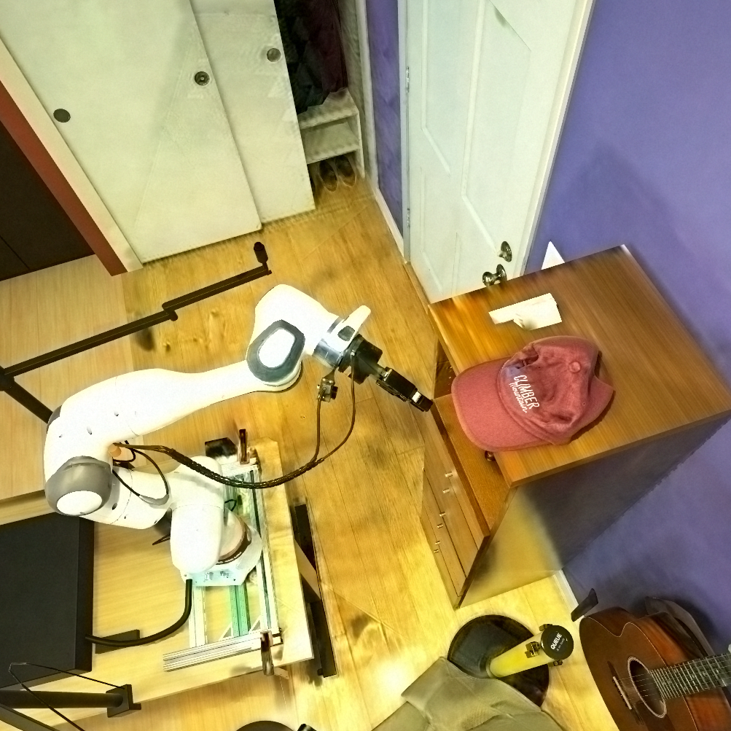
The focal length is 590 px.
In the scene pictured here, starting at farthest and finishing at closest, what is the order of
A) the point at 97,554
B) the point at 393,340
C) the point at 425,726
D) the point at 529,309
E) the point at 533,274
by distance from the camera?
the point at 393,340, the point at 425,726, the point at 97,554, the point at 533,274, the point at 529,309

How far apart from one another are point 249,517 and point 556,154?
1237mm

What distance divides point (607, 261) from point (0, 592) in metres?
1.676

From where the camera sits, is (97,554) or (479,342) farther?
(97,554)

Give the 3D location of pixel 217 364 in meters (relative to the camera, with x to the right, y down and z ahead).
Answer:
(-0.715, -0.007, 2.829)

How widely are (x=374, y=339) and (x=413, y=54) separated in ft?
4.113

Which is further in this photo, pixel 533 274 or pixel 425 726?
pixel 425 726

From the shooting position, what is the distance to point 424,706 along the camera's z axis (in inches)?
77.41

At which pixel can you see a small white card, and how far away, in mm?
[546, 313], 1043 mm

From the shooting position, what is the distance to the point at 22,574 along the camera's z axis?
155.0cm

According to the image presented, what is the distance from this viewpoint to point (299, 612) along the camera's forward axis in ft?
5.044

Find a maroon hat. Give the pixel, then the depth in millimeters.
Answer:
(498,417), 941 millimeters

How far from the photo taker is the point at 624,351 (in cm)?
102.0

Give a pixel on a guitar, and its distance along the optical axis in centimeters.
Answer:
(681, 689), 114.7 centimeters

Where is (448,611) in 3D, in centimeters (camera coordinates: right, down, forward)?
(31.3, 92.4, 220.0)

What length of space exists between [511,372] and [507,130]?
2.843 ft

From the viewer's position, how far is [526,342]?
41.06 inches

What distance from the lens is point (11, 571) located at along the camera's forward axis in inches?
61.32

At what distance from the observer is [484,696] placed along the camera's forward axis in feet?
6.206

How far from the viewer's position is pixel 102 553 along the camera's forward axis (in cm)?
165.6
